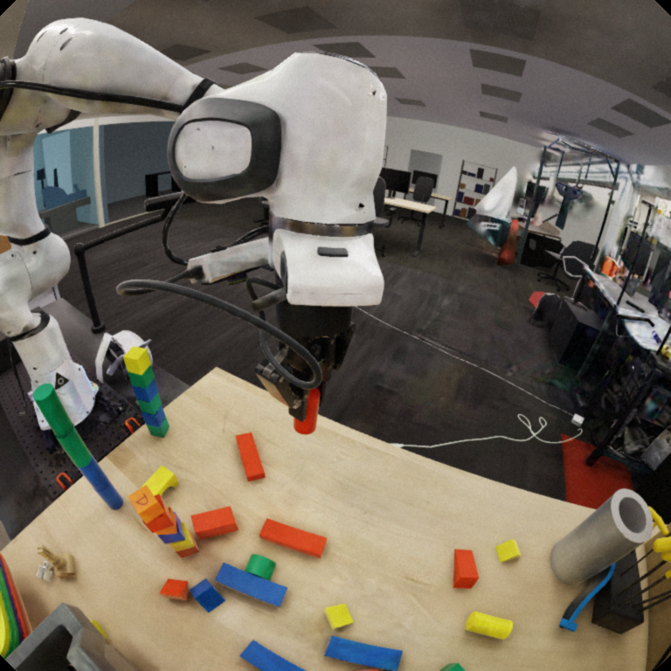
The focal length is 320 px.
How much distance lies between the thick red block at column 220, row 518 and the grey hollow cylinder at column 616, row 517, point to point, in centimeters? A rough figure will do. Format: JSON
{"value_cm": 54}
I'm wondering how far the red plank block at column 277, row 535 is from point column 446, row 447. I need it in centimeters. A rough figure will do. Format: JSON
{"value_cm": 148}
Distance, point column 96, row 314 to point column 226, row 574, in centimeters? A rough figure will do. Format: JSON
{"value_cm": 96}
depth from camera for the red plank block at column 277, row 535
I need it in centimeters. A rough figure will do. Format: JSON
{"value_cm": 38}
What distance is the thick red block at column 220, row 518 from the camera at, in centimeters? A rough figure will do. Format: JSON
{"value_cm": 37}
